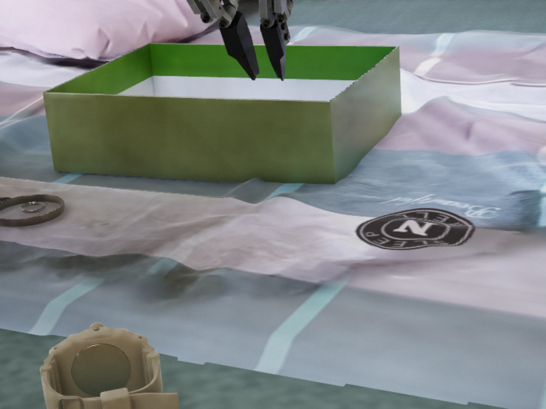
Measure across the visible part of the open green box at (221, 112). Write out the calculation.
Physical span: about 32.6 cm
Edges: (45, 111), (401, 115)
Span in the image = sqrt((401 - 45)^2 + (115 - 111)^2) = 356 px
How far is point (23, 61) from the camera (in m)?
1.44
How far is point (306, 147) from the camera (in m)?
0.89
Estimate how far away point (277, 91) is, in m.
1.10
